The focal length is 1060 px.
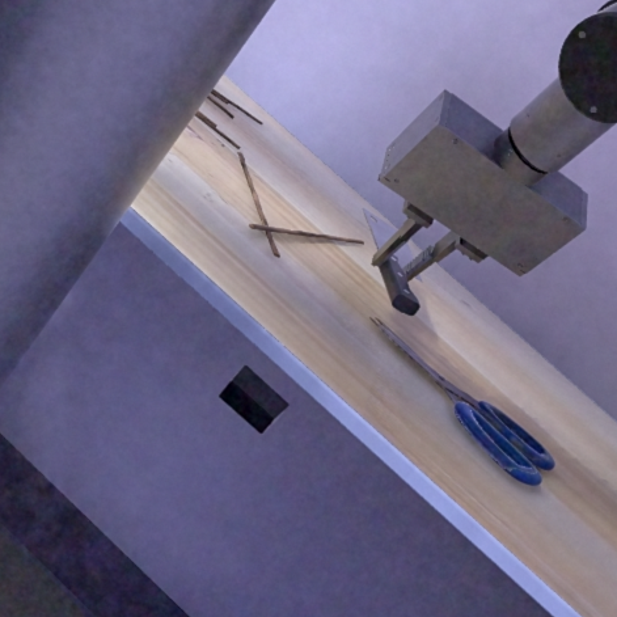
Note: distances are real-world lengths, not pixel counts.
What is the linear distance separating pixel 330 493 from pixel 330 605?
0.153 m

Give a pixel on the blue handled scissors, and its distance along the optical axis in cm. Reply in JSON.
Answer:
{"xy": [481, 427], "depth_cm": 82.8}

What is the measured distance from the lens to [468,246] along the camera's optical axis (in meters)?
0.851

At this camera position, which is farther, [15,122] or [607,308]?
[607,308]

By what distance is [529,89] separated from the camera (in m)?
1.215

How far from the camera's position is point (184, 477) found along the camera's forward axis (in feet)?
4.628

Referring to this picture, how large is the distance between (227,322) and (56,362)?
26.1 centimetres

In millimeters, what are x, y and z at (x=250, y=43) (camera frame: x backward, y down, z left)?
(-1315, -321, 70)

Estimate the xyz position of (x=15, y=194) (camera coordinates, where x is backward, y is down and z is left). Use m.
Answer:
(-0.471, -0.050, 0.128)

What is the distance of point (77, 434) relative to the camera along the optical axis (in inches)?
57.30

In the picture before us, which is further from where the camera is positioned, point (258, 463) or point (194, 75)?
point (258, 463)

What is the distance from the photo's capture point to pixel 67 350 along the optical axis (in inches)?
56.92

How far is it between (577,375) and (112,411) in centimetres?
61.9

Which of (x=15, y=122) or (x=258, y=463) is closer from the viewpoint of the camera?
(x=15, y=122)

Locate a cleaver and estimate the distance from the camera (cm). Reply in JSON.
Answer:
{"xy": [402, 301], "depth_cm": 83.7}

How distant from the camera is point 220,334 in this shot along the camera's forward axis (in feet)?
4.496

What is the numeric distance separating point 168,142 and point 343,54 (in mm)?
807

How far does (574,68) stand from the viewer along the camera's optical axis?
2.134ft

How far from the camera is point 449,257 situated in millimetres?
1264
